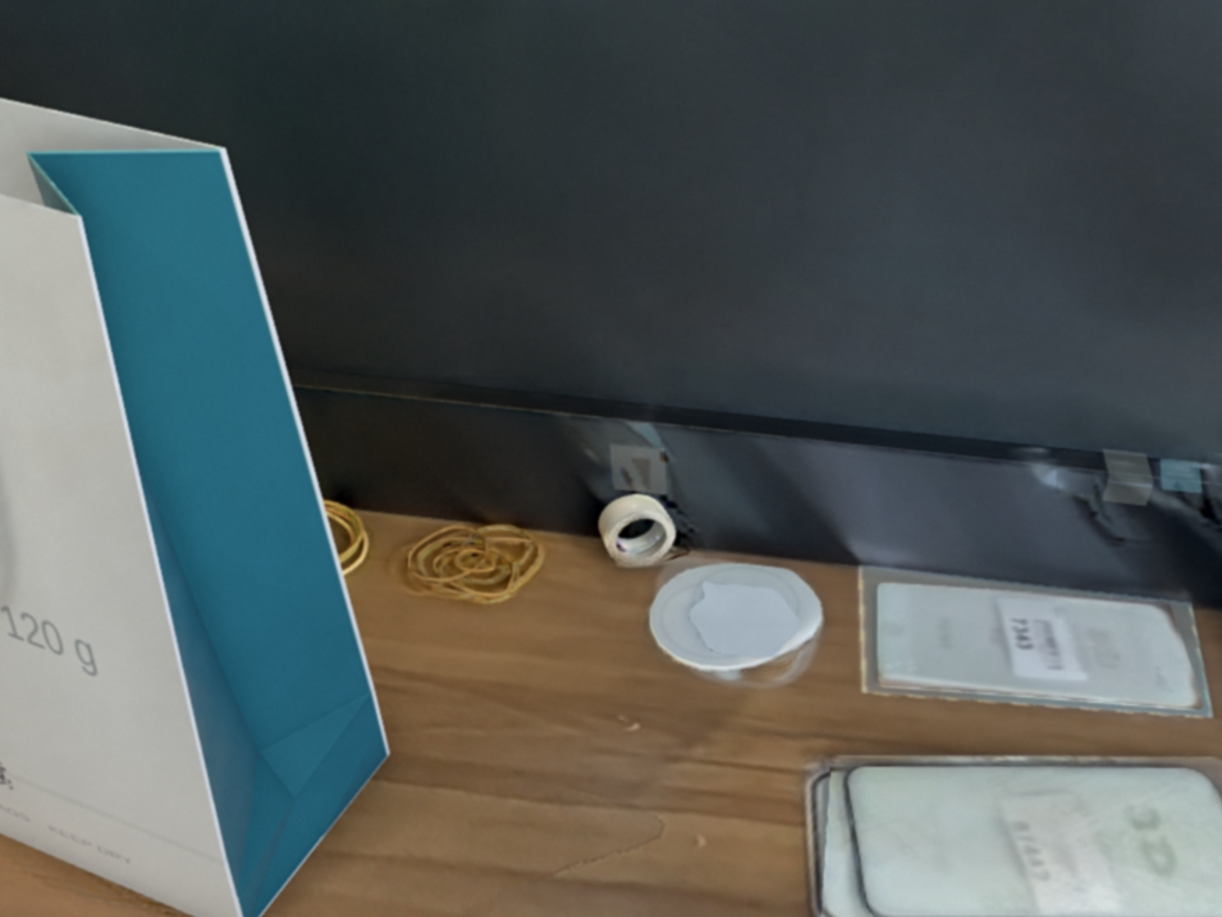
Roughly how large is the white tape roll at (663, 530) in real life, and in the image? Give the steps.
True size ≈ 3.3 cm
Opposite edges: (620, 497), (653, 562)
Size in the image = √((653 − 620)² + (562 − 497)²) = 73 px
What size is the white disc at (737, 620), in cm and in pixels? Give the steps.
True size ≈ 4.8 cm
Opposite edges: (689, 615), (800, 627)
Size in the image = √((800 − 689)² + (627 − 615)²) = 112 px
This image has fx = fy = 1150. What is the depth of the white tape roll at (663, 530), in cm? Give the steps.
Depth = focal length × true size / size in the image = 1150 × 3.3 / 73 = 52.0 cm
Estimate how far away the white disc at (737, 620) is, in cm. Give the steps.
Depth = focal length × true size / size in the image = 1150 × 4.8 / 112 = 49.3 cm
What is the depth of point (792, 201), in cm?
45.9
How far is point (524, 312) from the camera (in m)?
0.505
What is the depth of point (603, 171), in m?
0.461
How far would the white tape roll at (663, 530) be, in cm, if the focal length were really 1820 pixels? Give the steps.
Depth = focal length × true size / size in the image = 1820 × 3.3 / 73 = 82.3 cm
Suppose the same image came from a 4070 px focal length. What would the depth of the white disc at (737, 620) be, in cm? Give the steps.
Depth = focal length × true size / size in the image = 4070 × 4.8 / 112 = 174.4 cm
